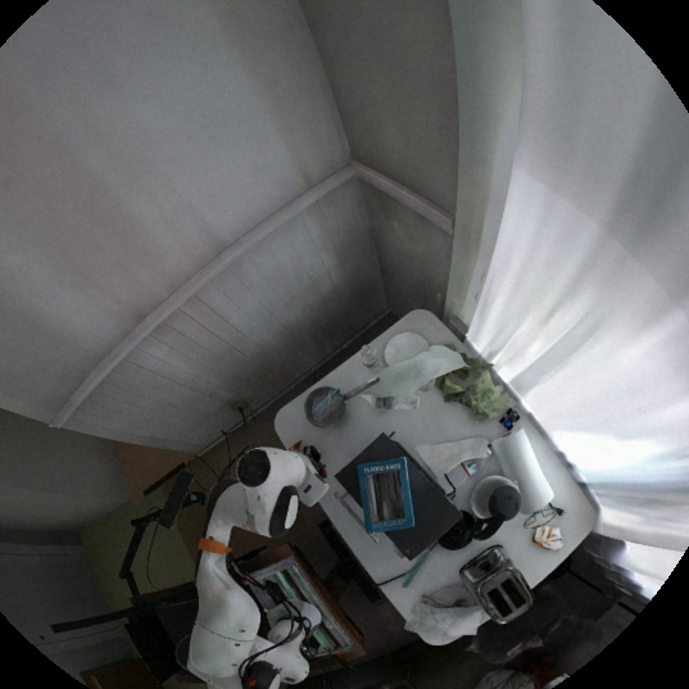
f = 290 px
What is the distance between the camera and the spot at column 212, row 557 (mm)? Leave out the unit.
411
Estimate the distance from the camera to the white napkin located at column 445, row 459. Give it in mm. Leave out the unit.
930
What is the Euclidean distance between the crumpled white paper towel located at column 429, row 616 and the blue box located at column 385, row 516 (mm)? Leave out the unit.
538
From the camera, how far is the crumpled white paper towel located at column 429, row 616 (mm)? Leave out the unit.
700
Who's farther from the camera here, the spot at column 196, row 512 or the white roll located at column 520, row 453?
spot at column 196, row 512
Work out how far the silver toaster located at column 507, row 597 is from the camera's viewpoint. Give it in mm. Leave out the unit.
561
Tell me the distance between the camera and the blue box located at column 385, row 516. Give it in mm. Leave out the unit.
701
